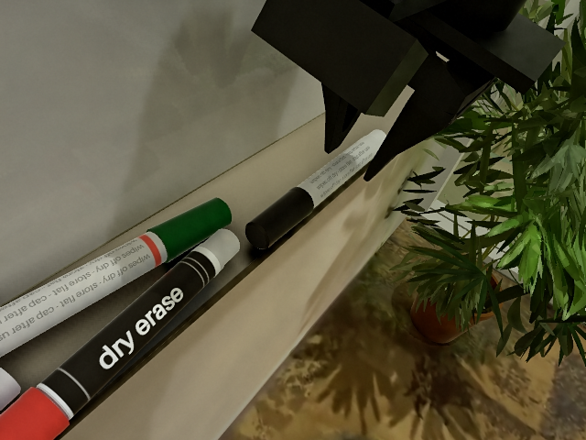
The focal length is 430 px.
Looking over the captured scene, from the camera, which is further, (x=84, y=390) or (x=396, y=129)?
(x=396, y=129)

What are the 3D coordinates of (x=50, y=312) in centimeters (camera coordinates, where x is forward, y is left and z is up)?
(15.9, 9.0, -3.4)

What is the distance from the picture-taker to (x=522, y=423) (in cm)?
108.1

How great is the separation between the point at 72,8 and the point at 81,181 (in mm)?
66

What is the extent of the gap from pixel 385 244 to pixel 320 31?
1358 millimetres

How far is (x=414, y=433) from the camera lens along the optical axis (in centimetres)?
100.5

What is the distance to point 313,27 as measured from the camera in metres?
0.12

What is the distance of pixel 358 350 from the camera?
1.13 m

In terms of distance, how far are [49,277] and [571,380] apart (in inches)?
55.92

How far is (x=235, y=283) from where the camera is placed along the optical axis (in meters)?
0.20

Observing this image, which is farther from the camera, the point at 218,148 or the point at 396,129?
the point at 218,148

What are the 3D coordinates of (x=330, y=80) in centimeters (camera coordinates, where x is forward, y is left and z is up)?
(11.7, -1.0, 3.8)

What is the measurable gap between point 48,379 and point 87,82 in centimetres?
10.0

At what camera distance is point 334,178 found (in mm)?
250

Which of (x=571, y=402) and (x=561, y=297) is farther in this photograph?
(x=571, y=402)

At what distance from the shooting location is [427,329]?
3.853 ft

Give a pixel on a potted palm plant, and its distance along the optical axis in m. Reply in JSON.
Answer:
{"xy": [453, 280], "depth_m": 0.673}

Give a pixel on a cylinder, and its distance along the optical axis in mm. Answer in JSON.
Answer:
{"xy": [255, 233], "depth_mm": 211}

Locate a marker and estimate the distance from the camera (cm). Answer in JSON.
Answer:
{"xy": [330, 177], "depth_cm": 24.8}

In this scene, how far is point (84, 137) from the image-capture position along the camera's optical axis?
0.16m
